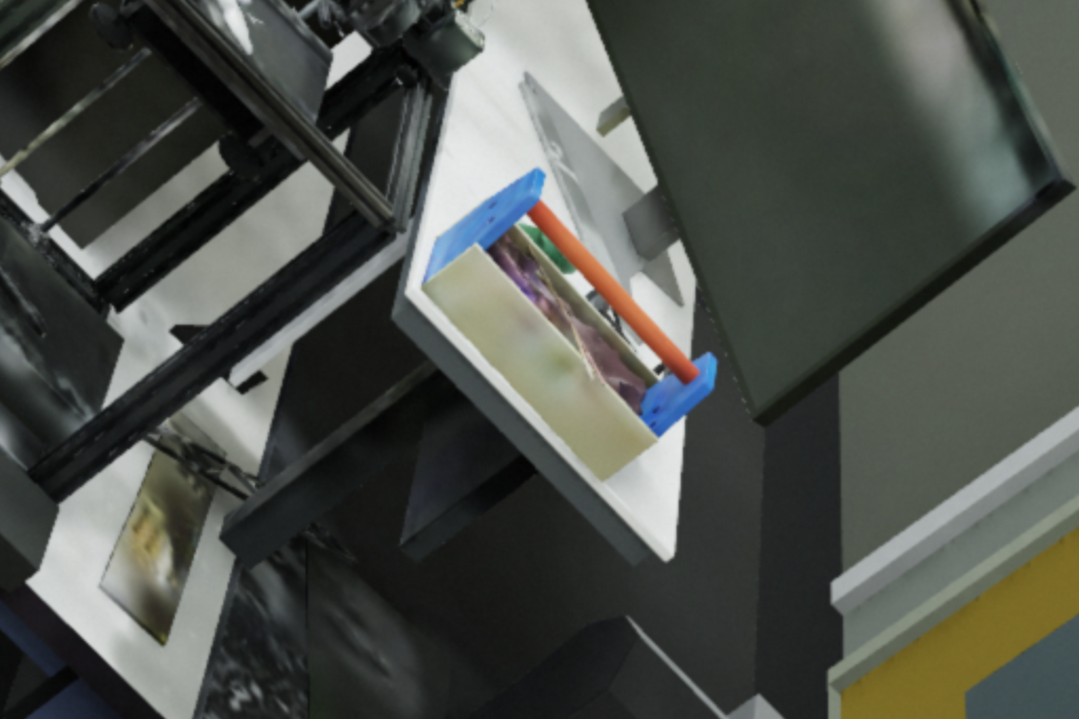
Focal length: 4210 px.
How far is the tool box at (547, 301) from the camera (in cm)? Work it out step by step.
Real span ≈ 26.1 cm
Edges: (466, 213), (665, 430)
Apparent span = √((665 - 466)² + (430 - 213)²) = 294 px
Depth = focal length · real span / apparent span = 4210 · 26.1 / 294 = 373.7 cm
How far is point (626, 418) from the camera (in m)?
3.710
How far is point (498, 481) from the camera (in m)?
3.825
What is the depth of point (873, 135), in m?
3.965
